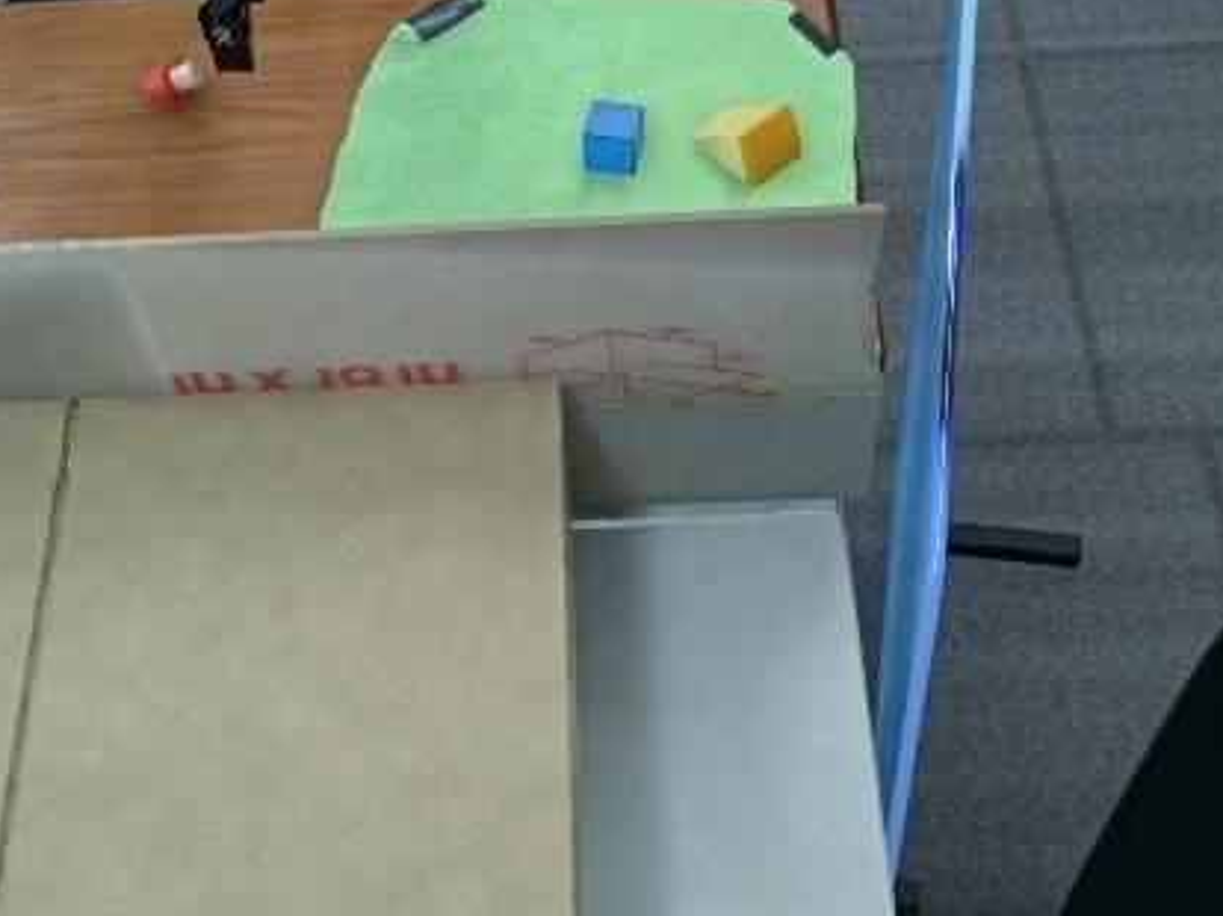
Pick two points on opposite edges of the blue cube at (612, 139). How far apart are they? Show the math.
Actual size ~ 3.9 cm
Edge pixels: (609, 174), (617, 103)
Apparent size = sqrt((617 - 609)**2 + (174 - 103)**2) = 71 px
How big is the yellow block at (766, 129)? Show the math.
Actual size ~ 4.8 cm
Edge pixels: (721, 162), (791, 112)
Apparent size = sqrt((791 - 721)**2 + (162 - 112)**2) = 86 px
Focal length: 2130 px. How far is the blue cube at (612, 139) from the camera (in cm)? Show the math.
Distance from the camera = focal length * actual size / apparent size = 2130 * 3.9 / 71 = 117.0 cm
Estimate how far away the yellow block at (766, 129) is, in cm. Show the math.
Distance from the camera = focal length * actual size / apparent size = 2130 * 4.8 / 86 = 118.9 cm
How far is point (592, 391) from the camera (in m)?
1.09
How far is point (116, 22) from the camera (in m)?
1.32
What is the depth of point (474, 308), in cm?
101.8
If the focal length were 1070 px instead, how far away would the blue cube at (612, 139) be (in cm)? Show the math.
Distance from the camera = focal length * actual size / apparent size = 1070 * 3.9 / 71 = 58.8 cm
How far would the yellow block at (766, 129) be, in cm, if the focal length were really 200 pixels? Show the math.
Distance from the camera = focal length * actual size / apparent size = 200 * 4.8 / 86 = 11.2 cm
